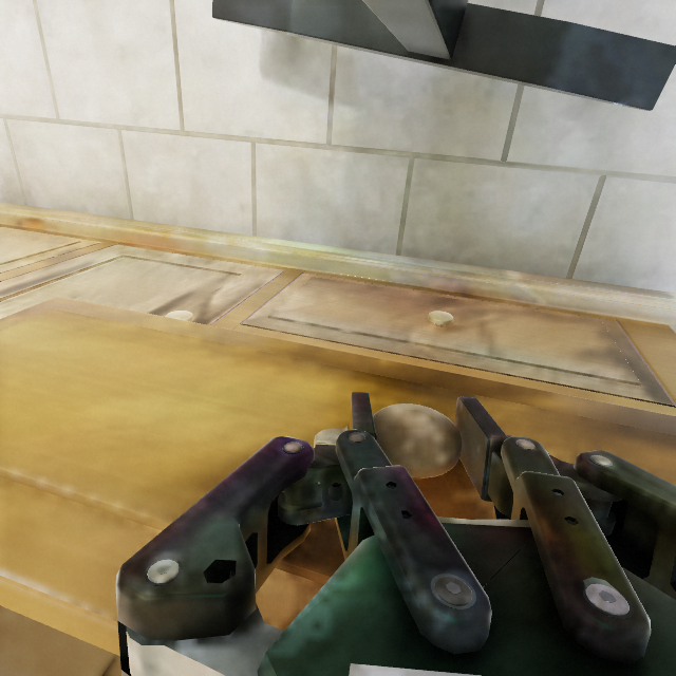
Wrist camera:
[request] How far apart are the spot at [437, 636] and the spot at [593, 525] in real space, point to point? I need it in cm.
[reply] about 4.1 cm
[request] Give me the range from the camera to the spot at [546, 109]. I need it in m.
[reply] about 0.667 m
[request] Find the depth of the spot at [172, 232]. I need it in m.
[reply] about 0.892 m
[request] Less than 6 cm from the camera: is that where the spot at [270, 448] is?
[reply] no
